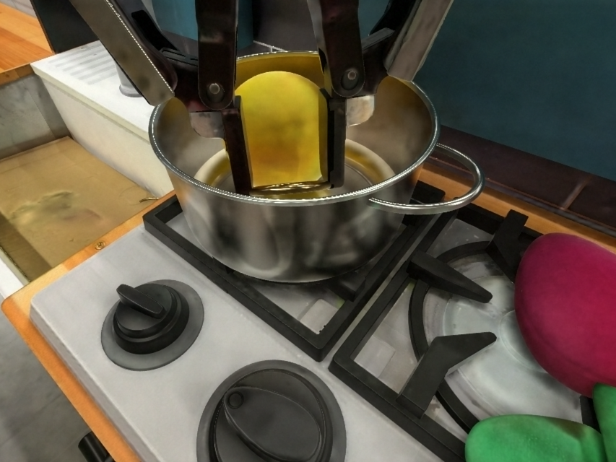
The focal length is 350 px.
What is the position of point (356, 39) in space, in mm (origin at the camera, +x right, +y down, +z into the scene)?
(16, -63, 117)

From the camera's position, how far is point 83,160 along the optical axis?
0.45 metres

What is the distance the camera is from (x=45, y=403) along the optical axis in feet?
2.24

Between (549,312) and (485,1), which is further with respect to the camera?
(485,1)

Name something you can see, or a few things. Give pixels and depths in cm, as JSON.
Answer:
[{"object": "stove knob", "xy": [152, 327], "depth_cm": 15.8}]

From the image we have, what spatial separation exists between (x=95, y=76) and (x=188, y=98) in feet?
1.17

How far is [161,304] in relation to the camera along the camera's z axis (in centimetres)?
16.1

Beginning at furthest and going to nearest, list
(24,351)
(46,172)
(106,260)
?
(24,351)
(46,172)
(106,260)

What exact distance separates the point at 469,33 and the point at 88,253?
258mm

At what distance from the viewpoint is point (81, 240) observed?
0.35 metres

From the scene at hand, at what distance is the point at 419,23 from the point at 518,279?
112mm

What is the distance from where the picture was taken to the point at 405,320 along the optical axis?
18.2cm

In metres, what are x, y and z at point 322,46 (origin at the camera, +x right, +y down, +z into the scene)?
(0.005, -0.065, 0.125)

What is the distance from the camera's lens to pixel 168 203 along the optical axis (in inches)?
8.63

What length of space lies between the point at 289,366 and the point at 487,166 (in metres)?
0.21

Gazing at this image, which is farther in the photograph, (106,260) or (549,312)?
(106,260)

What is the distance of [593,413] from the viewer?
0.14 metres

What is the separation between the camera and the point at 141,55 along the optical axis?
10.7cm
